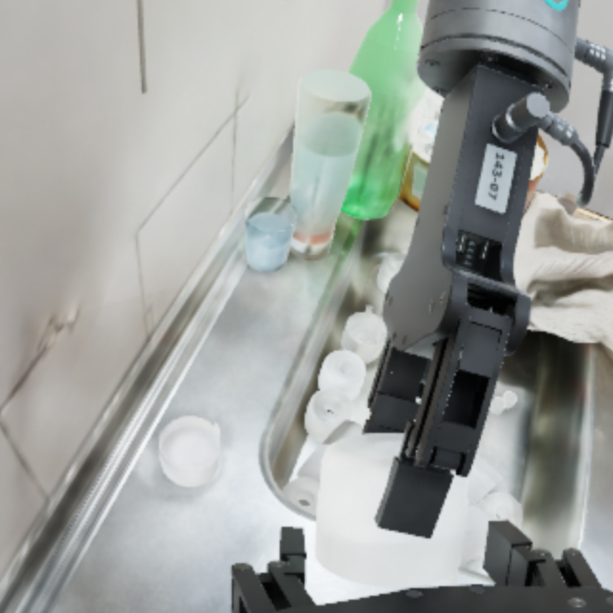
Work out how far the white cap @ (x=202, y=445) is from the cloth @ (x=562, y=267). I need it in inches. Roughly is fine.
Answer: 19 in
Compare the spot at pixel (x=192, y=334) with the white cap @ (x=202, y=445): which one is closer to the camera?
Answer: the white cap @ (x=202, y=445)
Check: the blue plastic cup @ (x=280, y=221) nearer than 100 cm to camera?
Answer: yes
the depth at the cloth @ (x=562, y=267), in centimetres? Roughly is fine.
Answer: 70 cm
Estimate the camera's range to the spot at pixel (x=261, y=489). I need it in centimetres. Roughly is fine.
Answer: 52 cm
